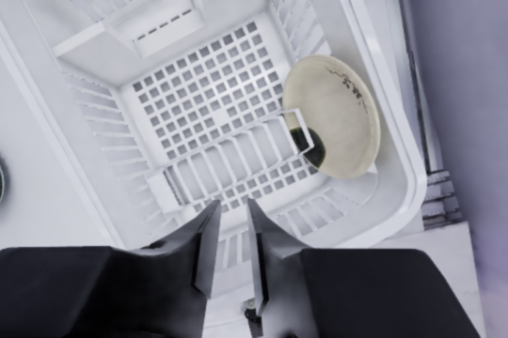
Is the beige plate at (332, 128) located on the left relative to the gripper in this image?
nope

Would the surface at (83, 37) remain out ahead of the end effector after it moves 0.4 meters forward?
nope

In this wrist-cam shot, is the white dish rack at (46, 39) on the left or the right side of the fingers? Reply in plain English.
The white dish rack is positioned to the gripper's left.

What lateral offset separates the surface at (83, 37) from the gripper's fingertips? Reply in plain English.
In the left-right direction, the surface at (83, 37) is displaced from the claw by 0.171 meters left.

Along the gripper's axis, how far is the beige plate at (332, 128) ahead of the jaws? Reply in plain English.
Counting only the direction the gripper points, the beige plate at (332, 128) is ahead of the jaw tips by 0.123 meters.

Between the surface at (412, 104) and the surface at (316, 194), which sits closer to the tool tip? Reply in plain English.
In the comparison of the surface at (412, 104) and the surface at (316, 194), the gripper's nearest is the surface at (316, 194).

